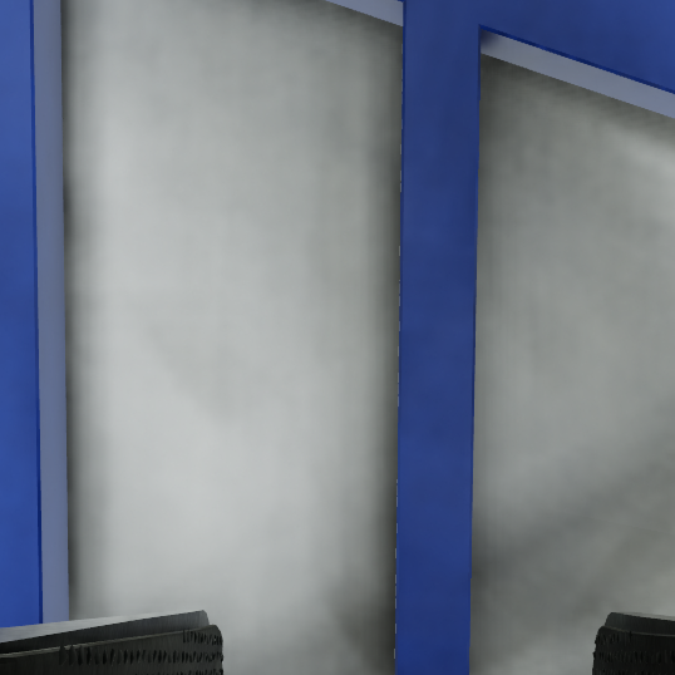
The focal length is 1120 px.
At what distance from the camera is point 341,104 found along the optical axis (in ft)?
0.44

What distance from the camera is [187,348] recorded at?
5.24 inches

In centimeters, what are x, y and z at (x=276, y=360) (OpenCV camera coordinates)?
(-0.7, 0.3, 13.4)

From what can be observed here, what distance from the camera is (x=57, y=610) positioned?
125 millimetres

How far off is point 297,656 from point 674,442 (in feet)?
0.18

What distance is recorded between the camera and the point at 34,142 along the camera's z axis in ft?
0.39

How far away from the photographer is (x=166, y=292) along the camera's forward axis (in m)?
0.13

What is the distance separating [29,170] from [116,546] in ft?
0.15

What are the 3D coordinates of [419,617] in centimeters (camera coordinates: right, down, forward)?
(0.9, 3.0, 11.7)

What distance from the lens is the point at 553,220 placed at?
0.454 ft

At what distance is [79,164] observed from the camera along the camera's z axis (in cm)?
13.1

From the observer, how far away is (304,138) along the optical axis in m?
0.13

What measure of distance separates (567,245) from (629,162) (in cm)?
1.3

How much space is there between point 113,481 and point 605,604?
64 mm

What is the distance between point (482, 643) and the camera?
0.14 metres

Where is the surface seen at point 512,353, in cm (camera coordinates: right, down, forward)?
(2.2, 0.2, 13.8)

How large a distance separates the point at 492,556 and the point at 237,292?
46 mm

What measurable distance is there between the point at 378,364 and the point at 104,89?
0.148 ft
